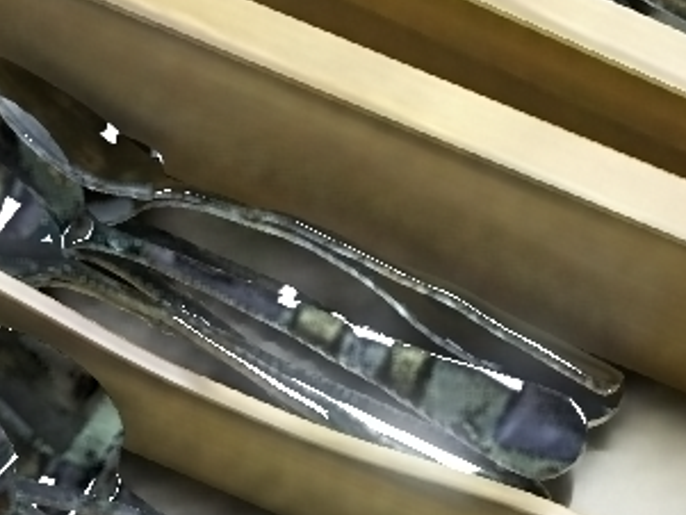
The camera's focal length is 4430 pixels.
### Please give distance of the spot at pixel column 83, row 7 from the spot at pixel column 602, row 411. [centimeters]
14.0 cm

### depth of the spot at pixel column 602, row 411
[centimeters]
94.5 cm

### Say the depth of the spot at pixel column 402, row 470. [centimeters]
90.0 cm

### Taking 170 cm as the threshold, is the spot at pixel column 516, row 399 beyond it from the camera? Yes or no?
no

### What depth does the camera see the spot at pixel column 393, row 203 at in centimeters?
95.1 cm

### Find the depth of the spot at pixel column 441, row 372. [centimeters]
93.9 cm

